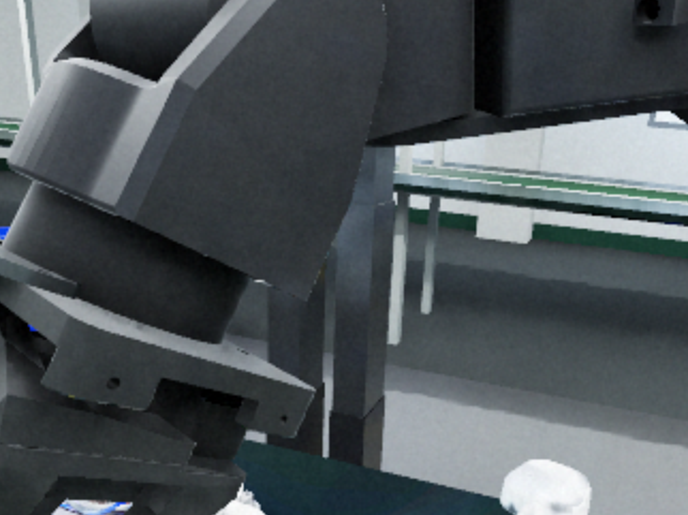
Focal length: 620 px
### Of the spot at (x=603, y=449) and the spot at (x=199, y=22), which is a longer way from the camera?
spot at (x=603, y=449)

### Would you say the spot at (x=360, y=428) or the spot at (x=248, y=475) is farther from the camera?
spot at (x=360, y=428)

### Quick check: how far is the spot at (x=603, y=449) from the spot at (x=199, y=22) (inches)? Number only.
78.4

